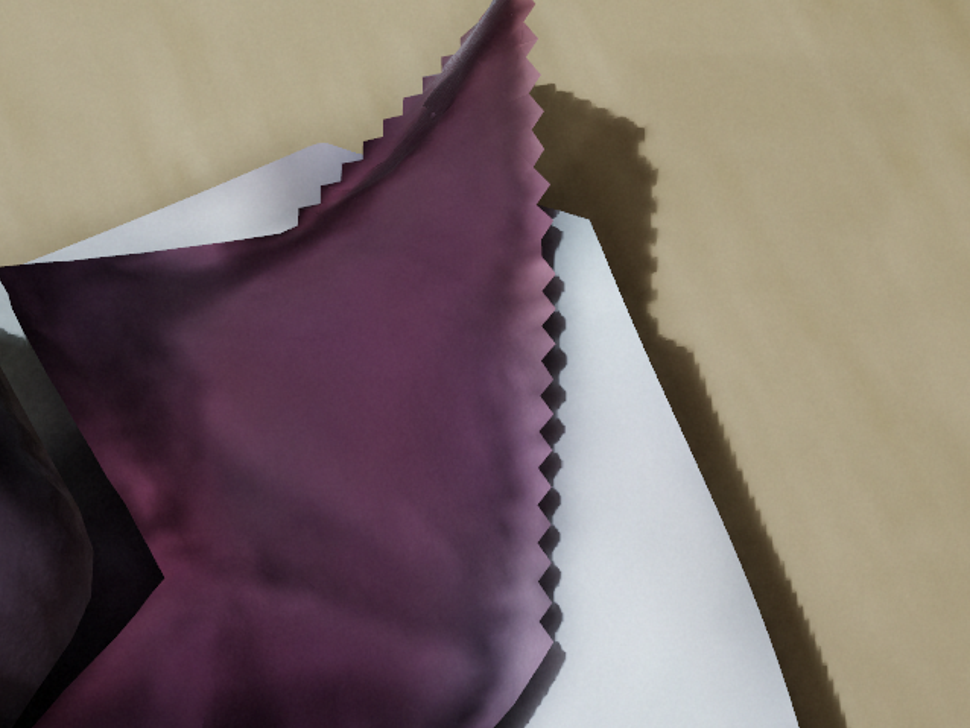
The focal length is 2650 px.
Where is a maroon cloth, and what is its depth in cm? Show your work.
Position in the image: (353, 335)
Edges: (39, 361), (542, 360)
Size in pixels = √((542 - 39)² + (361 - 360)²) = 503 px
True size ≈ 5.2 cm
Depth = focal length · true size / size in pixels = 2650 · 5.2 / 503 = 27.4 cm
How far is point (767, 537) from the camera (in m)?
0.288
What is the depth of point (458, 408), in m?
0.263
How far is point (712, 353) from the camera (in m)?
0.300
